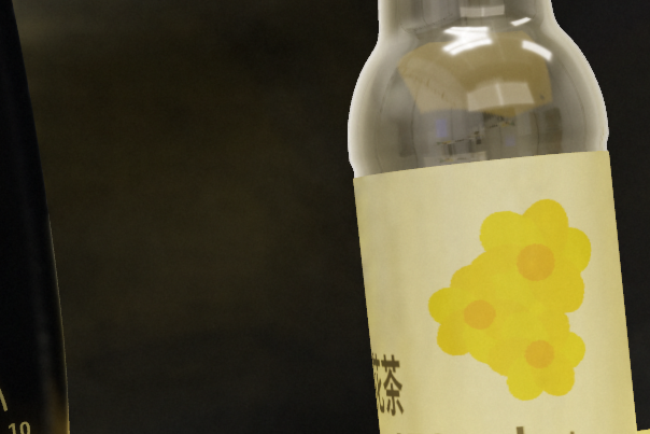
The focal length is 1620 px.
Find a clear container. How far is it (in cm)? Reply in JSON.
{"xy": [439, 181], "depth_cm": 37.3}
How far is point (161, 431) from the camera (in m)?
0.778
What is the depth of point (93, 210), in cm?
72.5
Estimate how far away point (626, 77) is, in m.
0.838
